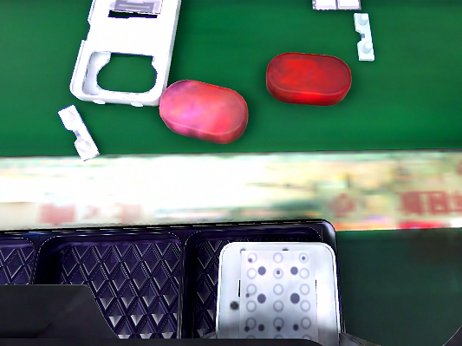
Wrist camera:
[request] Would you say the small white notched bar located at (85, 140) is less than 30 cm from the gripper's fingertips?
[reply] yes
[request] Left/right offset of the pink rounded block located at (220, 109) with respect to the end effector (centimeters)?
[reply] left by 3.6 cm
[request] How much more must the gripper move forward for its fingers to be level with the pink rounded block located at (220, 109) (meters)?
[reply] 0.087 m
